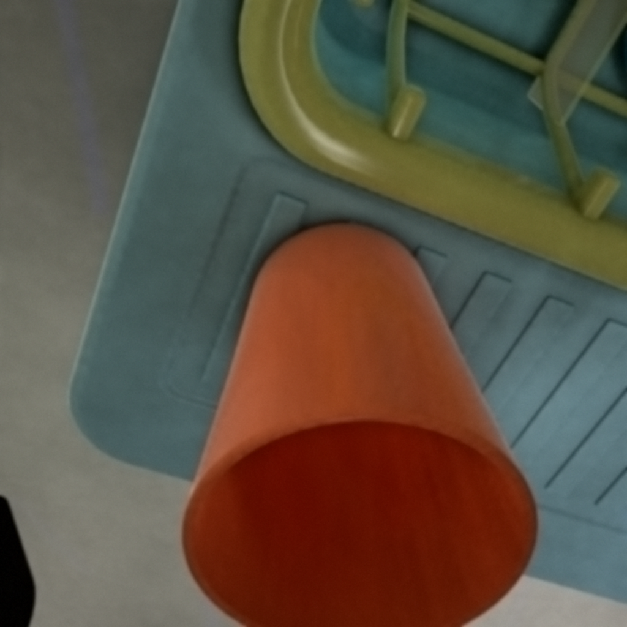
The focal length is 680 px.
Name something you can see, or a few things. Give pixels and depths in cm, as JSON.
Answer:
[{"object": "yellow dish rack", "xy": [312, 102], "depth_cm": 10.1}, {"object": "orange cup", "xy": [343, 432], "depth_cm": 12.0}]

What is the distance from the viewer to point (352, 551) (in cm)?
10.1

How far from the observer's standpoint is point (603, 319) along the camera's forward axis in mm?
131

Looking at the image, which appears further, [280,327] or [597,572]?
[597,572]

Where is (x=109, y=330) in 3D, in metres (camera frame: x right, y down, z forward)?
(-0.039, 0.003, 0.130)

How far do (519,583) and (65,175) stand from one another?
10.03 inches

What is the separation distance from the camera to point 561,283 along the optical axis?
127 millimetres

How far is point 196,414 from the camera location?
14.2cm

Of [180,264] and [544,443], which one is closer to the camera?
[180,264]

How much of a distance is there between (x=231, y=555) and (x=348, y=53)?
0.103 meters

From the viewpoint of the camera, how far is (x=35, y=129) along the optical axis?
196mm

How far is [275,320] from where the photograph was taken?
0.093m

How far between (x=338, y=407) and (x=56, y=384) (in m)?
0.200

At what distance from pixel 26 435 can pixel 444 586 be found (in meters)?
0.209

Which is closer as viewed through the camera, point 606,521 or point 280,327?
point 280,327

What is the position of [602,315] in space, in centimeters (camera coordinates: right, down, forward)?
(5.5, 0.0, 13.0)

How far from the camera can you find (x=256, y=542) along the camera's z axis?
95 millimetres

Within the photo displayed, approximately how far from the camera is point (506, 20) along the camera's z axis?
14.7cm
